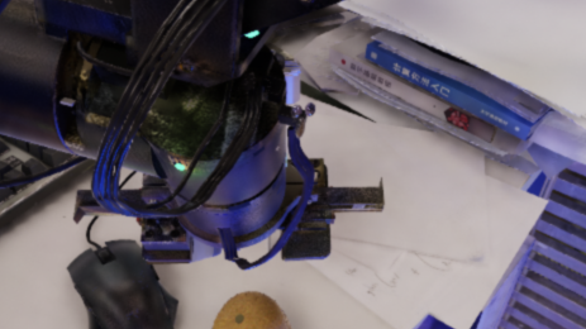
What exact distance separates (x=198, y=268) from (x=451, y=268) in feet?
0.745

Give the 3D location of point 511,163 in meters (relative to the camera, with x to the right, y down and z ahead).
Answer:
(0.252, -0.001, 0.583)

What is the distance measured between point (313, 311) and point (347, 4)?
1.305 feet

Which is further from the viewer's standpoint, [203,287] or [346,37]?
[346,37]

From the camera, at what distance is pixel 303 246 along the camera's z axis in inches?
11.63

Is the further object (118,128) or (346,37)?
(346,37)

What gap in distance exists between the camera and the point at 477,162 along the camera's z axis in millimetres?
583

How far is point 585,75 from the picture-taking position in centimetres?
51.4

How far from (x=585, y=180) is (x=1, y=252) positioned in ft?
2.868

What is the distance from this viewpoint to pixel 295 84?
0.324 meters

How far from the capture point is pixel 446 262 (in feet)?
1.519

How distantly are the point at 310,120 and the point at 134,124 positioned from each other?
0.544 metres

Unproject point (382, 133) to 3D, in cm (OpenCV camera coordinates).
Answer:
(11.0, -3.8, 62.7)

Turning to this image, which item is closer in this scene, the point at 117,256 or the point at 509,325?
the point at 117,256

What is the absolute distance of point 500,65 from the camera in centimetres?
54.4

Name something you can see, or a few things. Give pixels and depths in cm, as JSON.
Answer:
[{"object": "white book", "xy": [351, 49], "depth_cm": 70.0}, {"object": "brown kiwi", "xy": [238, 324], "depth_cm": 33.8}, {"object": "black mouse", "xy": [130, 316], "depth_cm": 38.4}, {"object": "papers", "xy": [524, 43], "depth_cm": 56.9}]

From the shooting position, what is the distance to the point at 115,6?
17.1cm

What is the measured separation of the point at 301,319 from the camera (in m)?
0.417
